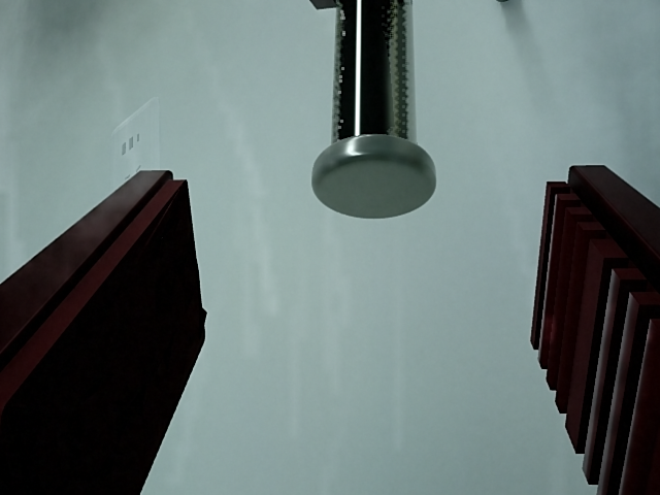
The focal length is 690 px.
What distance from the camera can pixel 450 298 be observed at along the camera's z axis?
36.0cm

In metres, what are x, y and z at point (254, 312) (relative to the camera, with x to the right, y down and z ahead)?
(-0.050, 0.043, 0.454)

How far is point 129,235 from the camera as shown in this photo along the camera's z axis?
62 millimetres

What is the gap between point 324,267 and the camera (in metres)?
0.43

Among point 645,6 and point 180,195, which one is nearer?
point 180,195

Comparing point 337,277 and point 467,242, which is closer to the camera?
point 467,242

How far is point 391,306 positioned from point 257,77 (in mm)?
245

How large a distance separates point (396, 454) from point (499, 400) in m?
0.06

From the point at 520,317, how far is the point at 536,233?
0.04 metres

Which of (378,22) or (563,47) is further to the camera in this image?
(563,47)

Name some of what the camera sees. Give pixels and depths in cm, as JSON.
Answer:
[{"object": "silver metal pin", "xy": [369, 53], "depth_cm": 9.4}]

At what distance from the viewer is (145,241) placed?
0.06 m

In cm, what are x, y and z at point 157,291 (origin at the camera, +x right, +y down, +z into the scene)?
(-1.6, 0.4, 6.5)

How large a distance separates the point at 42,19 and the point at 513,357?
81.1 centimetres

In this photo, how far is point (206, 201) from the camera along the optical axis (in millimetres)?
529

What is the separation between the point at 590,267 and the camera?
5.9 centimetres

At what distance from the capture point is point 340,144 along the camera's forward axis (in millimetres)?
86

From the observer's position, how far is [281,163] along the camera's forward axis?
1.594 feet
